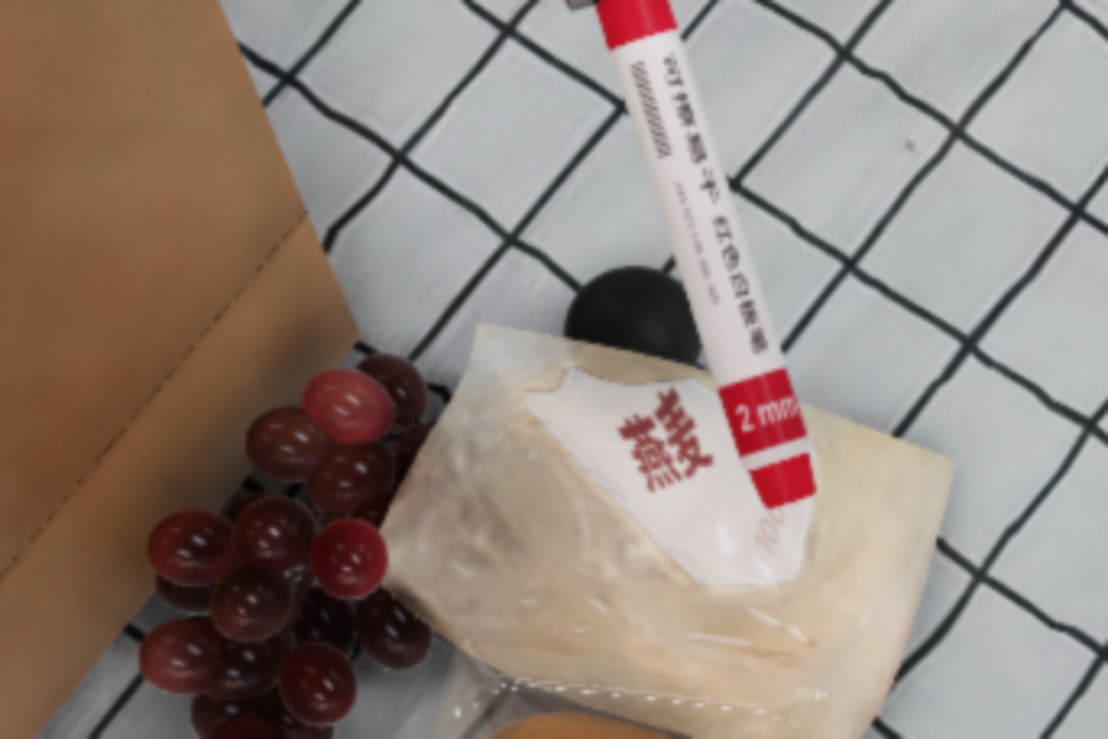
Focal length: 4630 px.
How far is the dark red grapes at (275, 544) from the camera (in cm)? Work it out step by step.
Real size ≈ 6.0 cm
Endpoints: (149, 539), (388, 549)
Size in pixels = √((388 - 149)² + (549 - 539)²) = 239 px
Depth = focal length · real size / size in pixels = 4630 · 6.0 / 239 = 116.2 cm
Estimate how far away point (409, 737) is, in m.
1.154
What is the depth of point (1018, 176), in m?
1.221
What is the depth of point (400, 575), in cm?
114.3
